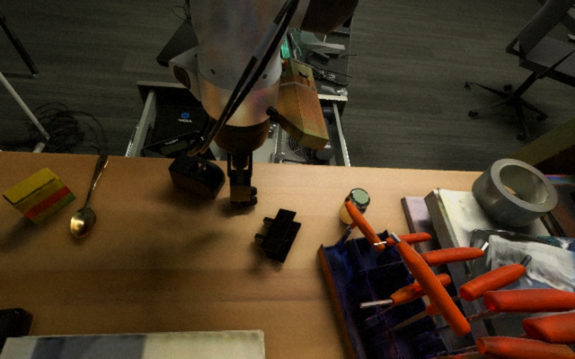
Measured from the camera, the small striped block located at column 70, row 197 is 18.8 inches away.
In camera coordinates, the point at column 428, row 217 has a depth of 21.3 inches.
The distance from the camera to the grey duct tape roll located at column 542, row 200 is 18.7 inches.
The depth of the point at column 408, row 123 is 84.1 inches.
